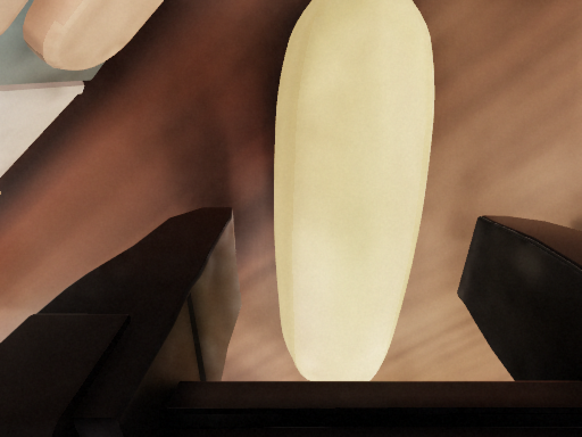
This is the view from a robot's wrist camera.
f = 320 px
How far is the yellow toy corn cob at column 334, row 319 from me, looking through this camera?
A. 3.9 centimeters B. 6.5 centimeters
B. 6.5 centimeters
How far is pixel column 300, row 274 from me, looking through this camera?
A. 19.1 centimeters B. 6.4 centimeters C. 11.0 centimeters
B. 6.4 centimeters
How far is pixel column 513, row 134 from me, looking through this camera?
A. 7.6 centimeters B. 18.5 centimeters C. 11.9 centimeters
A. 7.6 centimeters
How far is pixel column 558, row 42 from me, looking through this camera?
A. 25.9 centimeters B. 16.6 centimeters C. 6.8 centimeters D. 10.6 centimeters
C. 6.8 centimeters
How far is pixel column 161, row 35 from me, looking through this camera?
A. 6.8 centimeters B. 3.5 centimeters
A. 6.8 centimeters
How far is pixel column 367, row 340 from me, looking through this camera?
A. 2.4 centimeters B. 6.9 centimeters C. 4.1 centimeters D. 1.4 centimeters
B. 6.9 centimeters
